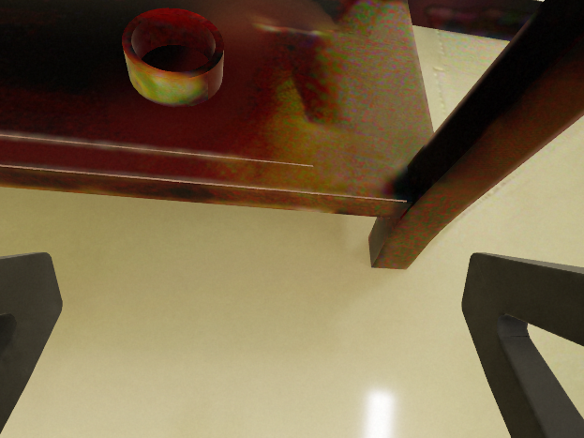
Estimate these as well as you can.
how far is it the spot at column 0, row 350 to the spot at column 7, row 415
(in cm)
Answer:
1.2 centimetres
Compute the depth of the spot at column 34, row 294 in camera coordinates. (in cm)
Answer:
8.1 centimetres
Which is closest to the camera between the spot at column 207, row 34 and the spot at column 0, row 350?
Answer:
the spot at column 0, row 350
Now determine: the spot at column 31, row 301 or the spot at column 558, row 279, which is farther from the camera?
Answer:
the spot at column 31, row 301
